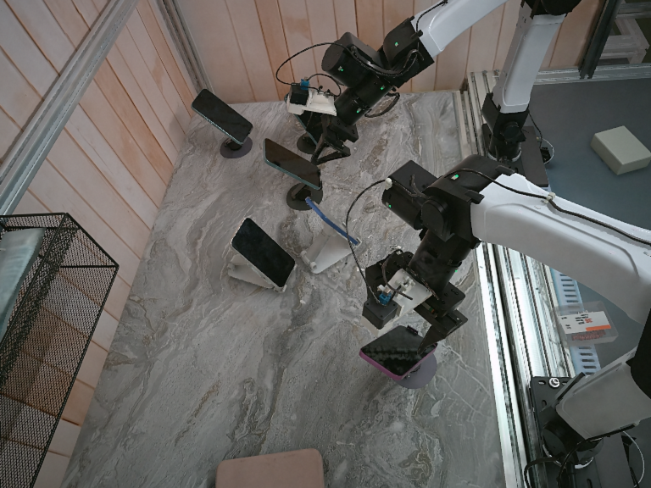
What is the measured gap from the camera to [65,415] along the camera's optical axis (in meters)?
0.771

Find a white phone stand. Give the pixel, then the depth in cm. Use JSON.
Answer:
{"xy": [241, 266], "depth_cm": 94.8}

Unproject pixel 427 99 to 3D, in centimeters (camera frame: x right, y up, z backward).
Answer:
(26.4, 37.4, -118.9)

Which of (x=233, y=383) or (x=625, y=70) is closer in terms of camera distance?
(x=233, y=383)

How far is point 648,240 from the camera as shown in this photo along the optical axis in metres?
0.366

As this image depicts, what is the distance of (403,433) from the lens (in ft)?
2.405

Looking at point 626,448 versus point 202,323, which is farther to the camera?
point 202,323

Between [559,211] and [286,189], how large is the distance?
0.732 m

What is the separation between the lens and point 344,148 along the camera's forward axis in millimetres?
870

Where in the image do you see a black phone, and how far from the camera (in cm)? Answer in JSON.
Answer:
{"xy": [397, 363], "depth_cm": 65.3}

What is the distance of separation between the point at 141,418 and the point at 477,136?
0.929 metres

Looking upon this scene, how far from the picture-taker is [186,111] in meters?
1.240

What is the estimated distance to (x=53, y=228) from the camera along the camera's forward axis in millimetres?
600

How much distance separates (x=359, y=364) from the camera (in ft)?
2.646

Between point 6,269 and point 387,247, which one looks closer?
point 6,269

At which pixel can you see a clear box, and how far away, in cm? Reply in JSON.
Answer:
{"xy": [575, 331], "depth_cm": 76.7}

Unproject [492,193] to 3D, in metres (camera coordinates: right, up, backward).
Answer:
(0.164, 0.050, -0.451)

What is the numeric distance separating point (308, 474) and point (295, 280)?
1.183ft

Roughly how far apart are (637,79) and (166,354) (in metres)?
1.260

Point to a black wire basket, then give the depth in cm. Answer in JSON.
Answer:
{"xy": [60, 229], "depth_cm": 56.0}

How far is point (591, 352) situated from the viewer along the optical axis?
30.27 inches
